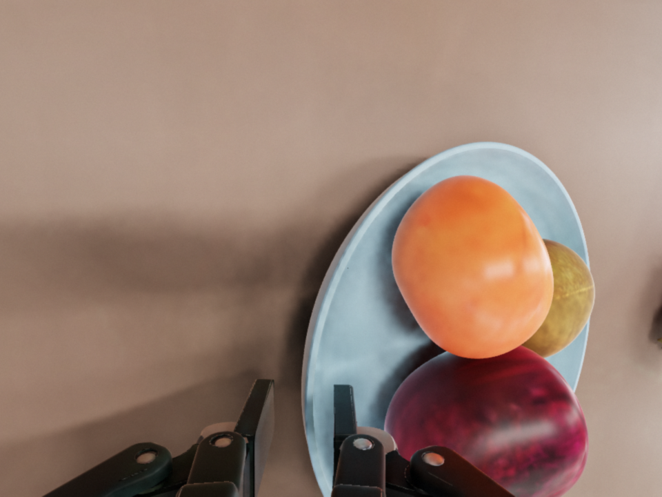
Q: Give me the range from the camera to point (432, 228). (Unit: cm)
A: Around 15.7 centimeters.
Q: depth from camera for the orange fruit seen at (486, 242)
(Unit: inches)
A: Around 5.7 inches.
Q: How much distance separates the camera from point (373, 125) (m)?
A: 0.189 meters, roughly.
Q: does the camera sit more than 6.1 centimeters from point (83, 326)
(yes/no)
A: Yes
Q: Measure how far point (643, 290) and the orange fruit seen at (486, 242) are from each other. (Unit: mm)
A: My estimate is 308 millimeters.
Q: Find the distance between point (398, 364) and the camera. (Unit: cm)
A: Close to 20.9 centimeters.
